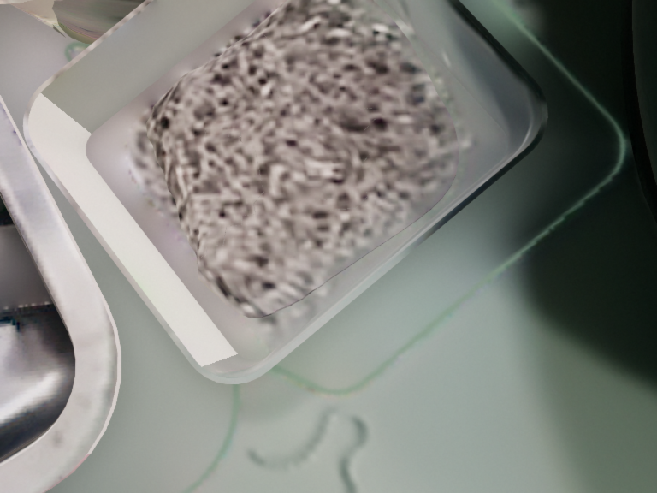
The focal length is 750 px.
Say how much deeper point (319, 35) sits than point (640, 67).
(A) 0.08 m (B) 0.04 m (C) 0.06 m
C
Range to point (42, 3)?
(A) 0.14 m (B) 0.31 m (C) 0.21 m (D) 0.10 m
C
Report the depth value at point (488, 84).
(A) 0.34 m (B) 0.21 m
B
